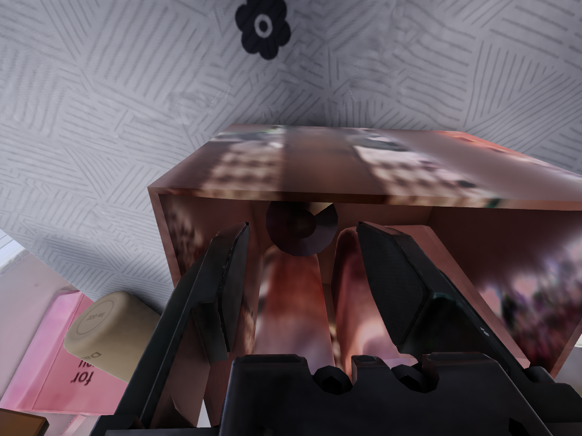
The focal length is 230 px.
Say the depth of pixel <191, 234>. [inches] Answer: 3.9
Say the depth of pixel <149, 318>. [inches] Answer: 11.2
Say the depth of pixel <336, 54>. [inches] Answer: 5.6
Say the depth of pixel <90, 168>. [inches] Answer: 7.5
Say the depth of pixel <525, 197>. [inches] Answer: 3.2
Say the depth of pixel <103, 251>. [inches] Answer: 9.8
